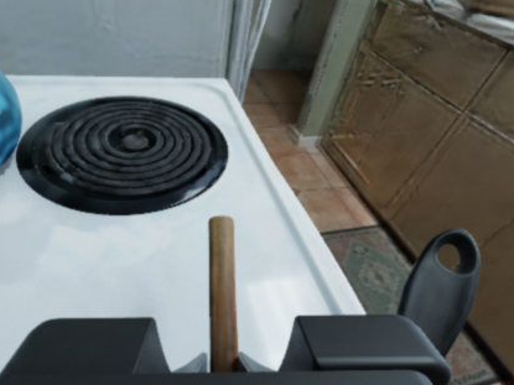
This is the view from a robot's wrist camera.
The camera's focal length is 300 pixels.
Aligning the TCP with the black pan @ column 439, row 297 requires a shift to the right.
